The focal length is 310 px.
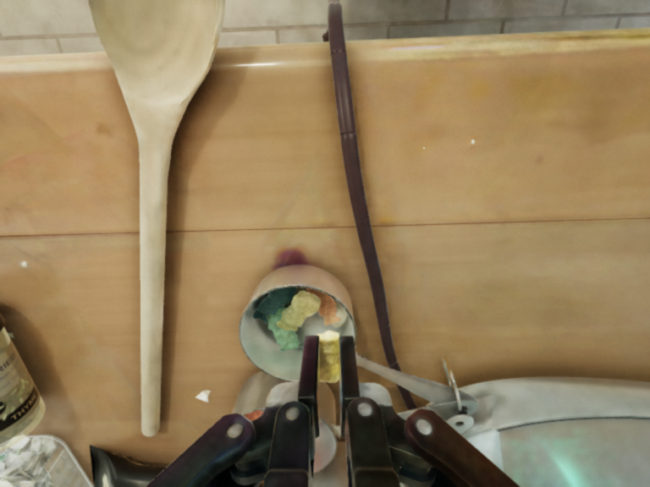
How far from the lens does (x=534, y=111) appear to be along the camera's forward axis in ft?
0.47

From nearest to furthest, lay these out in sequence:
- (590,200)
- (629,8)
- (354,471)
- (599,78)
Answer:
(354,471) < (599,78) < (590,200) < (629,8)

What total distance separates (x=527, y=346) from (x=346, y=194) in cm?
15.8

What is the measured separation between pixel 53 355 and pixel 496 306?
0.954ft

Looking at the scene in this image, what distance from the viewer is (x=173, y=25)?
126mm

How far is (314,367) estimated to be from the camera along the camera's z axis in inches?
5.06

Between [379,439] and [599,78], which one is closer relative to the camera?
[379,439]

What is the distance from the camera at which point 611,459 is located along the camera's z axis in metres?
0.15

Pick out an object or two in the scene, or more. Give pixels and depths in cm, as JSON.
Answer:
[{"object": "wooden spoon", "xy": [165, 44], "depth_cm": 12.8}, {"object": "power cord", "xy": [372, 271], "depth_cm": 15.4}]

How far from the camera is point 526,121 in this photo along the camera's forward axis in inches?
5.78

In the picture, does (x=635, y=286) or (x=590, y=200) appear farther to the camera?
(x=635, y=286)

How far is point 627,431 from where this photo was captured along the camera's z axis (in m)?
0.17

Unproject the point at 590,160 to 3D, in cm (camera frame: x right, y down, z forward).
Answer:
(13.1, -4.1, 15.4)

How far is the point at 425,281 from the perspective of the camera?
0.18 meters

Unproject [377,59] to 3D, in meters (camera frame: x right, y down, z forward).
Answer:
(0.023, -0.081, 0.138)

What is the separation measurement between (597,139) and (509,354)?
0.447 ft

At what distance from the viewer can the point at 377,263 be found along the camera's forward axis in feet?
0.50

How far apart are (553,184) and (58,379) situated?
0.33 meters
